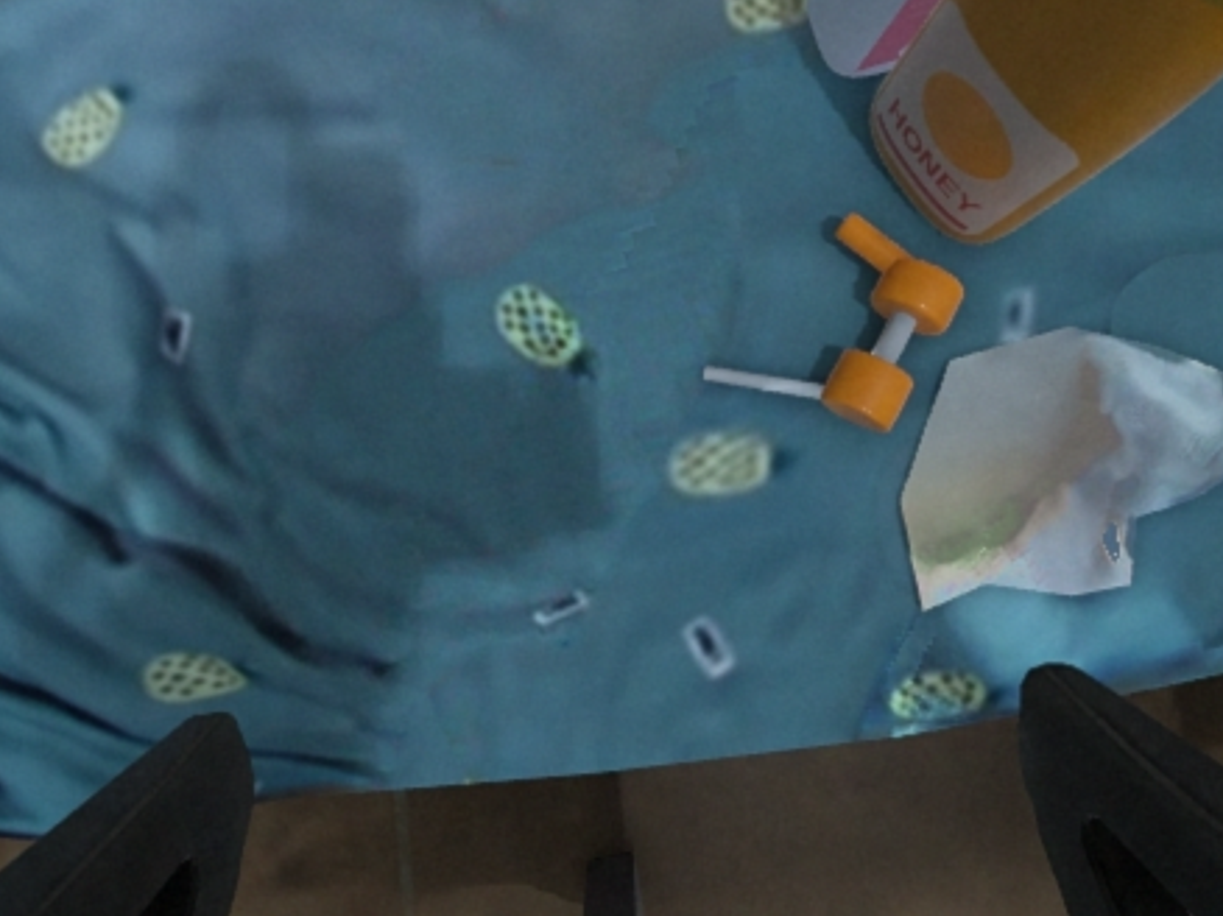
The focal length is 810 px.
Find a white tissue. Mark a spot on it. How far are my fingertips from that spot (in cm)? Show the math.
Where the fingertips would meet: pixel (627, 721), depth ≈ 9.8 cm
White tissue: pixel (1081, 445), depth ≈ 33.4 cm
Forward = object depth − fingertip depth = 33.4 − 9.8 = 23.6 cm
Right of the fingertips ≈ 19.9 cm
Down from the fingertips ≈ -0.7 cm
Straight-line distance = √(forward² + right² + down²) = √(23.6² + 19.9² + (-0.7)²) = 30.9 cm
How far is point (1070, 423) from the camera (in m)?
0.335
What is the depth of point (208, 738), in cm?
9.0
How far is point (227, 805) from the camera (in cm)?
9.4
